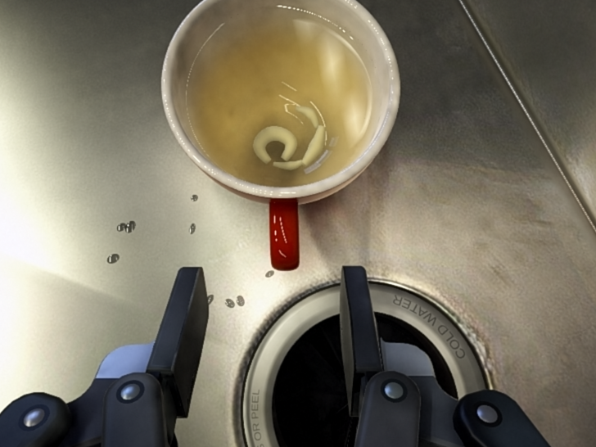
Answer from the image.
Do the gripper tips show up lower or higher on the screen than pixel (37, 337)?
Higher.
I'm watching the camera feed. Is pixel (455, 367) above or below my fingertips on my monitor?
Below.
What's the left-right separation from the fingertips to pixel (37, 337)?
11.8 cm to the left.
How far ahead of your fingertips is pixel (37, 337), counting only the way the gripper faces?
3.9 cm.
